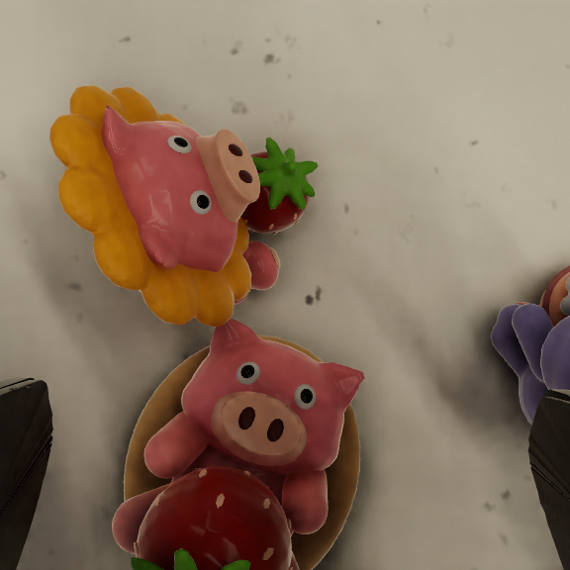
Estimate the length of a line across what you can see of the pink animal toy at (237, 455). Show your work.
Physical size ≈ 5.4 cm
Endpoints: (133, 433), (358, 482)
Size in the image = √((358 − 133)² + (482 − 433)²) = 230 px
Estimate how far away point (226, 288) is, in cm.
16.6
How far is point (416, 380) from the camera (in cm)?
19.8
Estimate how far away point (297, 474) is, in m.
0.164
